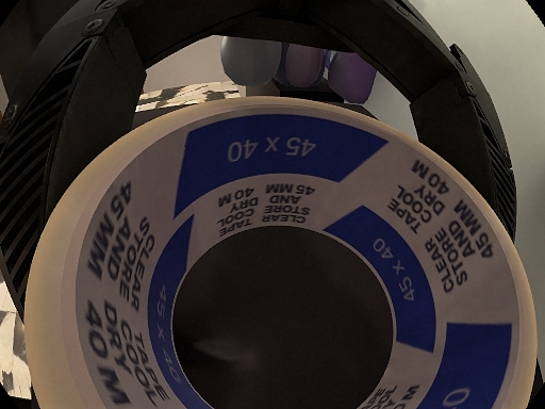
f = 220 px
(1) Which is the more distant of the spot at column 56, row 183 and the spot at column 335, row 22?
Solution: The spot at column 335, row 22.
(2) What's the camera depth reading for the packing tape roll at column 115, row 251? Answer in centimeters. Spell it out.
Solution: Three centimetres.
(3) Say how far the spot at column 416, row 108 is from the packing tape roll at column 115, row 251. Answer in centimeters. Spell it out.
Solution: Ten centimetres.
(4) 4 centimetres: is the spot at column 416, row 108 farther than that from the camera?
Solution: Yes.
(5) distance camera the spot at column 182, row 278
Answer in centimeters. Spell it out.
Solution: Six centimetres.
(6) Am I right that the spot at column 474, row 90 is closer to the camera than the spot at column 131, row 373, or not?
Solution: No.
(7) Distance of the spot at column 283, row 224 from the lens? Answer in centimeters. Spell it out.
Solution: Nine centimetres.
